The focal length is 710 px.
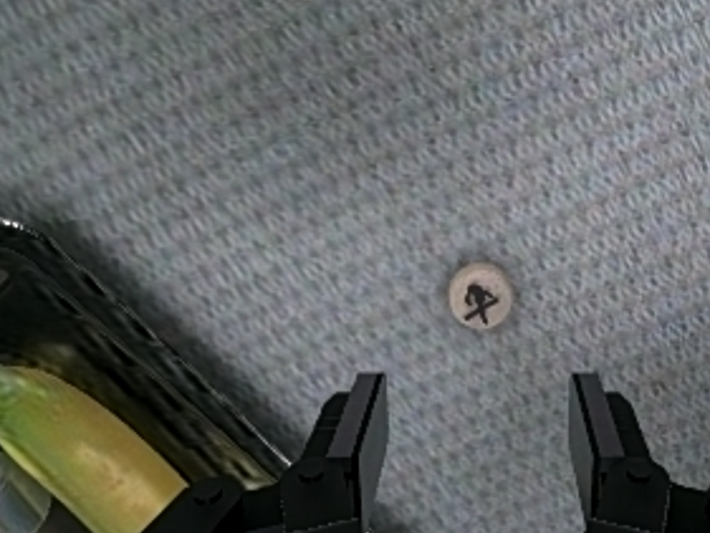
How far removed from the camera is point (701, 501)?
13.4cm

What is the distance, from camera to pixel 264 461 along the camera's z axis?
0.295m

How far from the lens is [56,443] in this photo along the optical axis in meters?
0.292

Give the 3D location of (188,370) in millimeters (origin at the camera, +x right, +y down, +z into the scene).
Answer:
(-58, 37, 285)

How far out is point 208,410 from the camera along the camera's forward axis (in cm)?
29.0

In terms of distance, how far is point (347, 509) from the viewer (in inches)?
5.42

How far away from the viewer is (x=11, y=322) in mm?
312

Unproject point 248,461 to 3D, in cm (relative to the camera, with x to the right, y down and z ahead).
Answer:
(-3.9, 7.7, 30.9)

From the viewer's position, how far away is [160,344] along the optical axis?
0.283 metres

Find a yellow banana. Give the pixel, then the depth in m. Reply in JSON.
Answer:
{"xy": [82, 461], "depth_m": 0.293}

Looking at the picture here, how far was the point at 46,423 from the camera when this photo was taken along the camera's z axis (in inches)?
11.51
